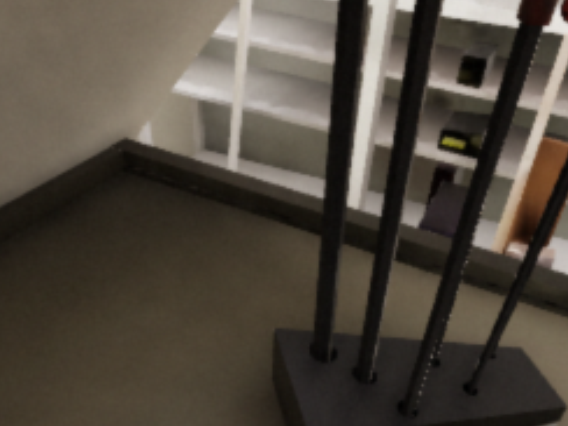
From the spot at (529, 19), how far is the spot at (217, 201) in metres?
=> 0.340 m
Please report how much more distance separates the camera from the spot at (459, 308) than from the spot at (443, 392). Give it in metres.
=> 0.092 m
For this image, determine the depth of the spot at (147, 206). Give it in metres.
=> 0.432 m
